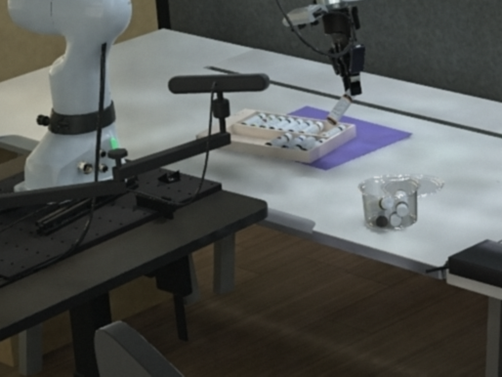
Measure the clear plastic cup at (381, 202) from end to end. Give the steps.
Actual size: about 9.9 cm
Opposite edges: (363, 202), (416, 202)
Apparent size = 416 - 363 = 53 px
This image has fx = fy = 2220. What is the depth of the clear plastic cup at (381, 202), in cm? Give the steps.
Depth = focal length * actual size / apparent size = 2220 * 9.9 / 53 = 414.7 cm
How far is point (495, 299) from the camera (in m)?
3.986
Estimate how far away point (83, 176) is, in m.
4.138
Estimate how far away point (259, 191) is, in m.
4.372
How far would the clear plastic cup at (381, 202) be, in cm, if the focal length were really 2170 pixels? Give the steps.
Depth = focal length * actual size / apparent size = 2170 * 9.9 / 53 = 405.3 cm
